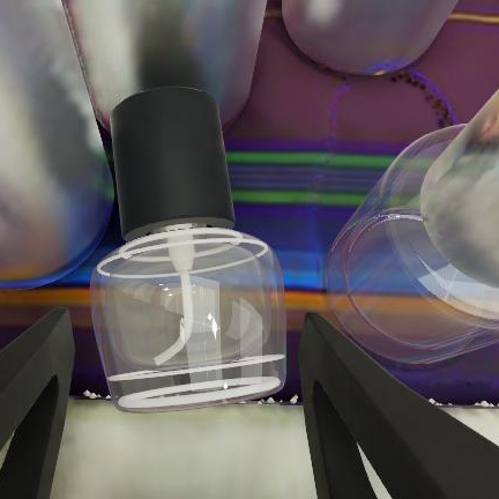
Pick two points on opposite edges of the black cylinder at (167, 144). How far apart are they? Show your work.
Real size ≈ 3.2 cm
Edges: (160, 86), (178, 223)
Size in pixels = sqrt((178 - 160)^2 + (223 - 86)^2) = 138 px
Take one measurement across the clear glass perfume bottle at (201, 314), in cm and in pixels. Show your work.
Real size ≈ 4.1 cm
Edges: (93, 328), (285, 304)
Size in pixels = sqrt((285 - 93)^2 + (328 - 304)^2) = 193 px
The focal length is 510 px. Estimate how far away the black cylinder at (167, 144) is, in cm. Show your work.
Distance = focal length * real size / size in pixels = 510 * 3.2 / 138 = 11.8 cm
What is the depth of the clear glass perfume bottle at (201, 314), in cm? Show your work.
Distance = focal length * real size / size in pixels = 510 * 4.1 / 193 = 10.8 cm
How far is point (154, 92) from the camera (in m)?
0.117
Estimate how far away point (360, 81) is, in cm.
16.8
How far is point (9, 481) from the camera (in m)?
0.096
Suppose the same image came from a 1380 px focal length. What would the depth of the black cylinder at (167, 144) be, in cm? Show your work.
Distance = focal length * real size / size in pixels = 1380 * 3.2 / 138 = 32.0 cm
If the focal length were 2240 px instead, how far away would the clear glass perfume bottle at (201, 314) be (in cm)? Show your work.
Distance = focal length * real size / size in pixels = 2240 * 4.1 / 193 = 47.6 cm
